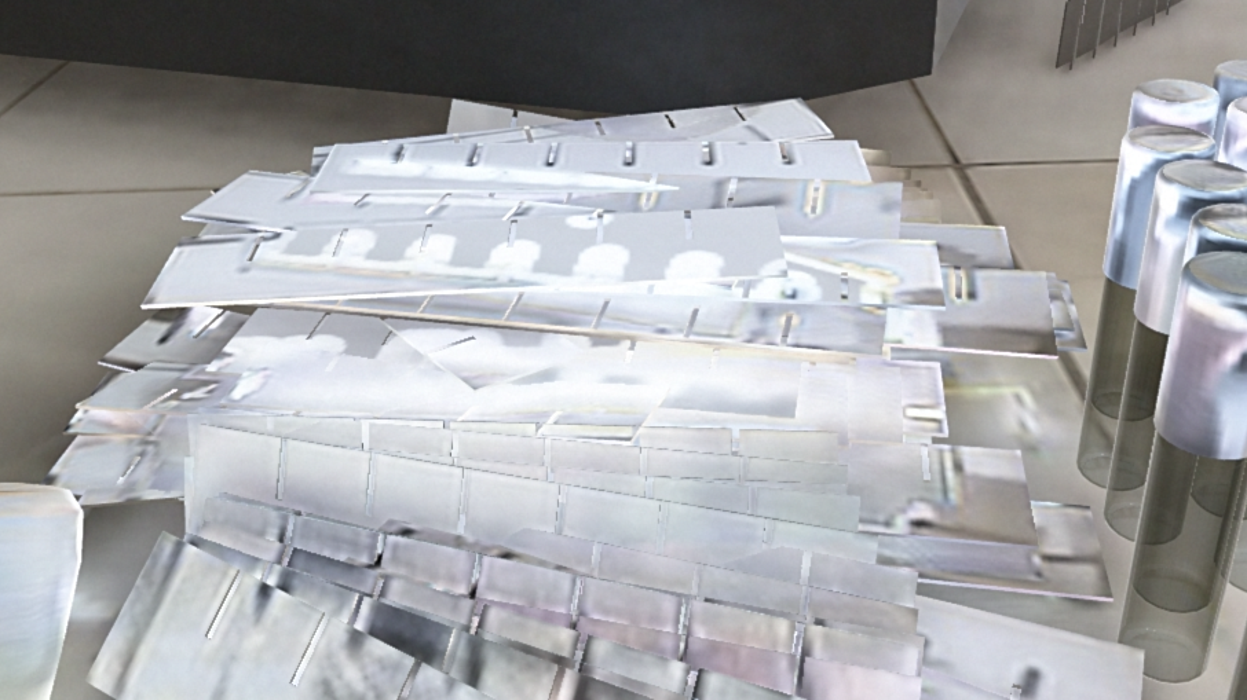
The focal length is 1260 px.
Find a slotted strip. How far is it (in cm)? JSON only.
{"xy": [657, 257], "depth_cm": 27.1}
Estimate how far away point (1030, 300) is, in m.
0.28
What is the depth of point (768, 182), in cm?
30.4
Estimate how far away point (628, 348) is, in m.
0.30
